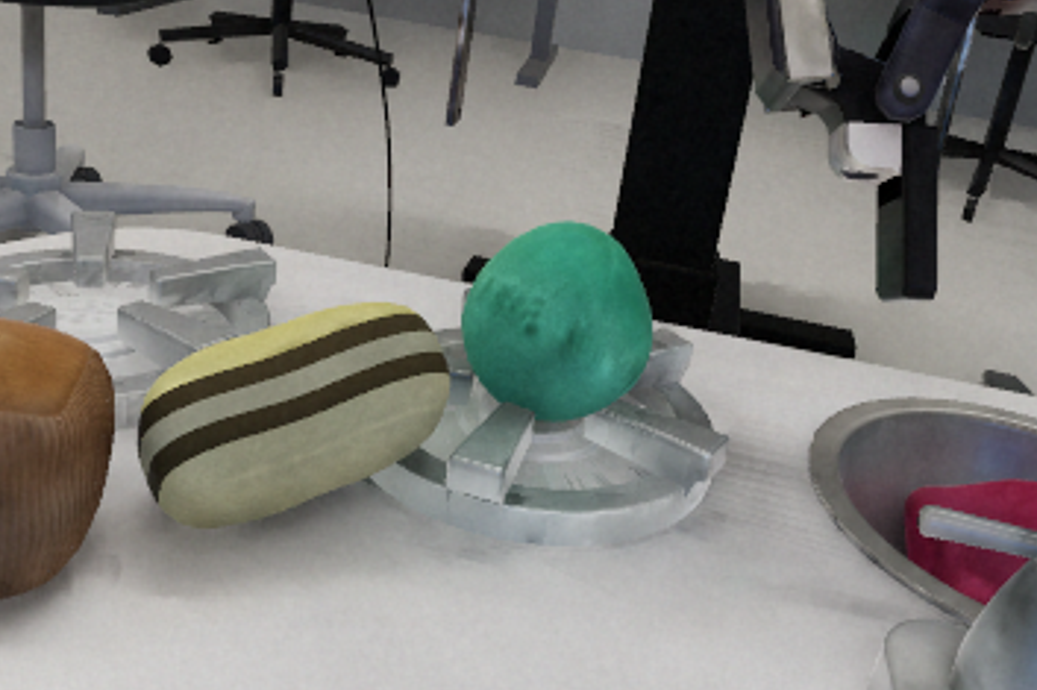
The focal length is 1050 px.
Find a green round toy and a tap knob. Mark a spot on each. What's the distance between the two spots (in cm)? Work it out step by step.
Green round toy: at (539, 295), depth ≈ 33.7 cm
Tap knob: at (1029, 653), depth ≈ 24.3 cm
Gap across the image ≈ 13.9 cm
Depth gap = 33.7 - 24.3 = 9.4 cm
Straight-line distance = √(gap across the image² + depth gap²) = √(13.9² + 9.4²) = 16.8 cm
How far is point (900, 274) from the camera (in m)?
0.224
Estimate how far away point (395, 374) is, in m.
0.295
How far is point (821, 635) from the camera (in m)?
0.298
